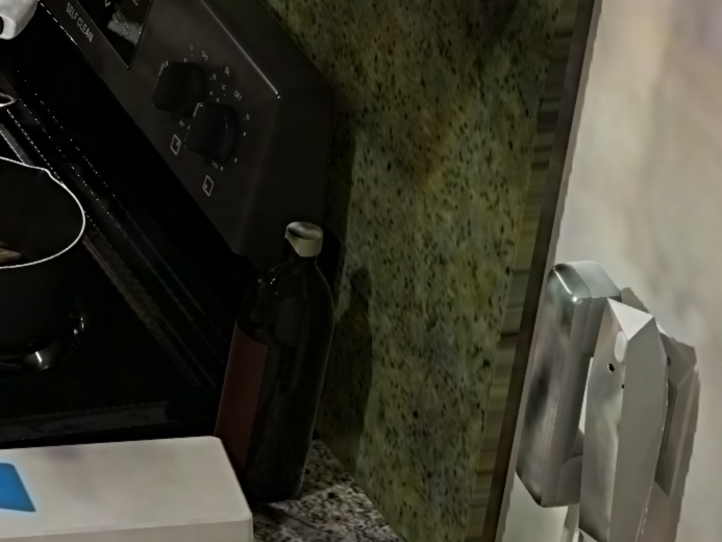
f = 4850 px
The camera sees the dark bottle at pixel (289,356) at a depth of 13.4ft.
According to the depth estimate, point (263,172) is 13.4ft from the camera.
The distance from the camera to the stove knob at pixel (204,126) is 13.5ft.
